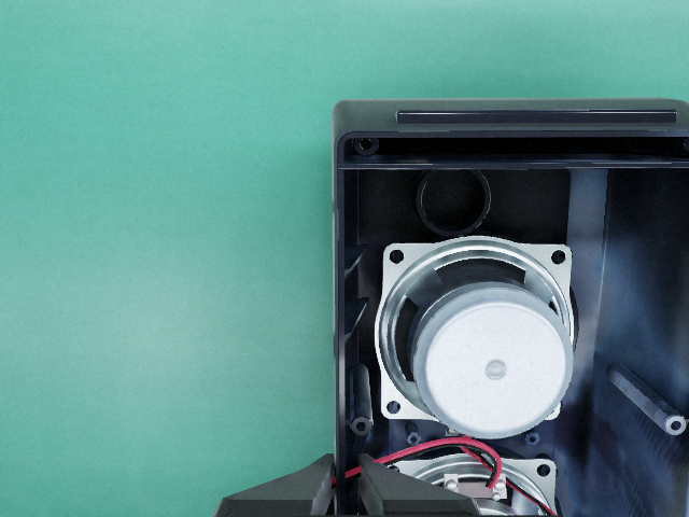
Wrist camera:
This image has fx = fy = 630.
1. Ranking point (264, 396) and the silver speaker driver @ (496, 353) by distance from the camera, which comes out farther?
That would be point (264, 396).
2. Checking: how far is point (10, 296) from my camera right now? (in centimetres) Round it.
Maybe 24 centimetres.
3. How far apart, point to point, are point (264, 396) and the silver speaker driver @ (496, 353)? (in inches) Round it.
roughly 4 inches
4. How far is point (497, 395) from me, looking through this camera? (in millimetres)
It's about 181 millimetres away.
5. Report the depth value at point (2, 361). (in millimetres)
The depth is 241 millimetres.
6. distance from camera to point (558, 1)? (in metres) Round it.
It's roughly 0.21 metres from the lens.
